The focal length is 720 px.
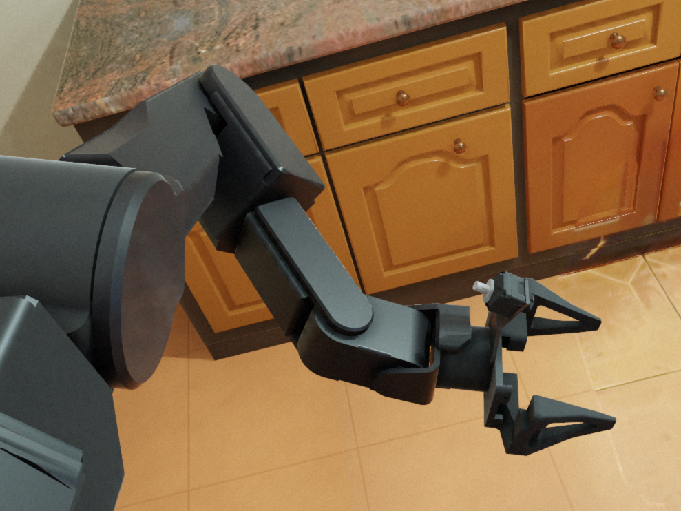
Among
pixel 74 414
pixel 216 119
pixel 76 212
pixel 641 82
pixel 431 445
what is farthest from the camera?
pixel 431 445

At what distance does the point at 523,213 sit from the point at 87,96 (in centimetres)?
107.1

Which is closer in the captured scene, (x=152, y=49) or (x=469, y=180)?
(x=152, y=49)

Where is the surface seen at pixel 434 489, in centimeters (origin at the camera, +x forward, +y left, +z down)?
(167.5, -22.2, 55.1)

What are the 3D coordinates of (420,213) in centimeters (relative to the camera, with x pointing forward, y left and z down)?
(175.9, -19.6, -10.4)

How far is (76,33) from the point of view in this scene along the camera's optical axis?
1.61m

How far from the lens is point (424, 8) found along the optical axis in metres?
1.35

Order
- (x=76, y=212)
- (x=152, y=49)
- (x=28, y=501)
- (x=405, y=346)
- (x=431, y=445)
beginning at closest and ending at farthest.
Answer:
1. (x=28, y=501)
2. (x=76, y=212)
3. (x=405, y=346)
4. (x=152, y=49)
5. (x=431, y=445)

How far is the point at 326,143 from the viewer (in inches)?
61.81

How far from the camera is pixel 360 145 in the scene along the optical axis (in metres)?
1.60

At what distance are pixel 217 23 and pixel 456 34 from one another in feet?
1.61

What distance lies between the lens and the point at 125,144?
480 millimetres

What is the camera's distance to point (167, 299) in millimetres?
429

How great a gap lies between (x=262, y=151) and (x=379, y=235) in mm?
1174

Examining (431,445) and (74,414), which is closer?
(74,414)

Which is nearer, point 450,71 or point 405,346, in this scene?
point 405,346

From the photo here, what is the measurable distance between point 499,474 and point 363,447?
0.34m

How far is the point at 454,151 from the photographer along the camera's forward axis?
163.5cm

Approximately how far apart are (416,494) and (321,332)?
1209 millimetres

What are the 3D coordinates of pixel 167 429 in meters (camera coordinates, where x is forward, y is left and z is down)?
(1.956, 0.474, 0.477)

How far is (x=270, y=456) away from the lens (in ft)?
6.00

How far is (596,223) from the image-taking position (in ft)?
6.12

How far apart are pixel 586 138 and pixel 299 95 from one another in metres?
0.68
